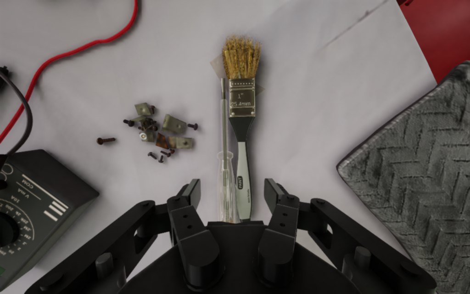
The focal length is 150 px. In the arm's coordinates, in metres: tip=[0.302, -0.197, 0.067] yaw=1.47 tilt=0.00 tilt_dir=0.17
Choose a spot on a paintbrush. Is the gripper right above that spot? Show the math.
Paintbrush: at (242, 56)
Going straight down, the gripper lands at: (232, 185)
Error right in the picture: about 0.010 m
Error up in the picture: about 0.125 m
Picture right, in the arm's axes = (cos(yaw), sin(yaw)) = (cos(1.47), sin(1.47)) = (0.101, 0.995)
Picture up, in the arm's axes = (-sin(yaw), cos(yaw)) = (-0.995, 0.101)
Move = error right * picture right + error up * picture up = 0.010 * (0.101, 0.995) + 0.125 * (-0.995, 0.101) = (-0.123, 0.023) m
Goal = tip + move = (0.302, -0.197) + (-0.123, 0.023) = (0.179, -0.174) m
Distance to move = sqrt((-0.123)^2 + 0.023^2) = 0.125 m
Lined up (within 0.02 m)? 0.125 >= 0.02, so no
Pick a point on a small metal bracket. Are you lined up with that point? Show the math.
Small metal bracket: at (141, 110)
Going straight down, the gripper lands at: (232, 185)
Error right in the picture: about -0.093 m
Error up in the picture: about 0.076 m
Picture right, in the arm's axes = (cos(yaw), sin(yaw)) = (cos(1.47), sin(1.47)) = (0.101, 0.995)
Picture up, in the arm's axes = (-sin(yaw), cos(yaw)) = (-0.995, 0.101)
Move = error right * picture right + error up * picture up = -0.093 * (0.101, 0.995) + 0.076 * (-0.995, 0.101) = (-0.085, -0.085) m
Goal = tip + move = (0.302, -0.197) + (-0.085, -0.085) = (0.217, -0.282) m
Distance to move = sqrt((-0.085)^2 + (-0.085)^2) = 0.120 m
Lined up (within 0.02 m)? 0.120 >= 0.02, so no
